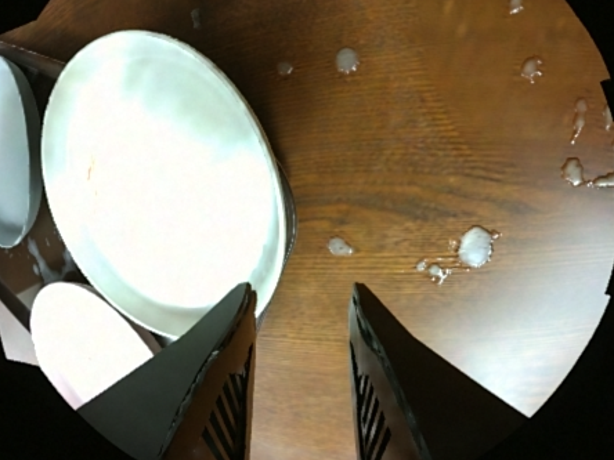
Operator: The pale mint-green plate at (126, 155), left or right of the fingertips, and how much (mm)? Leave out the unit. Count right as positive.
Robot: -107
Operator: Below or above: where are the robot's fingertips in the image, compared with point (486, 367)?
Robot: Above.
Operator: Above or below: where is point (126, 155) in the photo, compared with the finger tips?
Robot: Above.
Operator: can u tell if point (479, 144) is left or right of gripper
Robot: right
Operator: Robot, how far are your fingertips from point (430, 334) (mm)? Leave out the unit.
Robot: 116
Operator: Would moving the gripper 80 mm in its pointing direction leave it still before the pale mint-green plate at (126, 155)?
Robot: Yes.
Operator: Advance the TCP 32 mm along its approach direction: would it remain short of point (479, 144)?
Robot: Yes.
